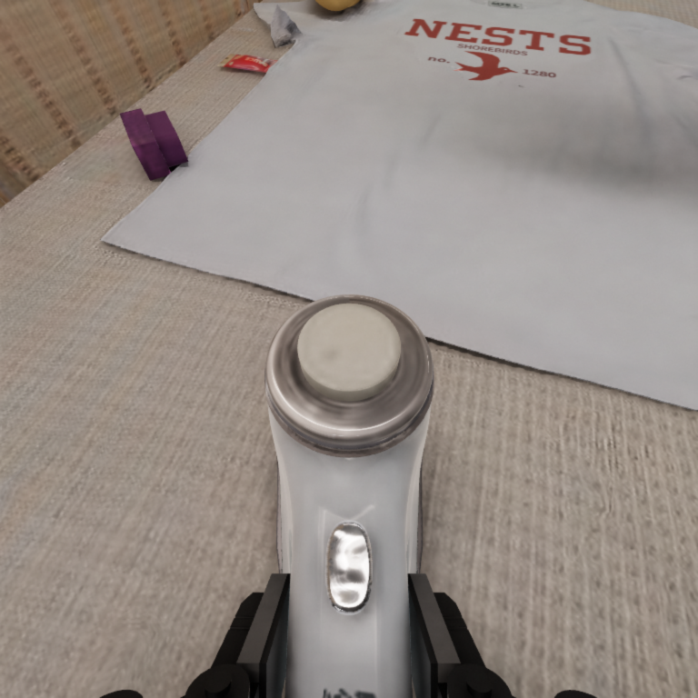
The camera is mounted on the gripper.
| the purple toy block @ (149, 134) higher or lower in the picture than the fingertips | higher |
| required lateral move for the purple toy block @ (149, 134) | left |
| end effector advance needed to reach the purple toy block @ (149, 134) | 18.1 cm |
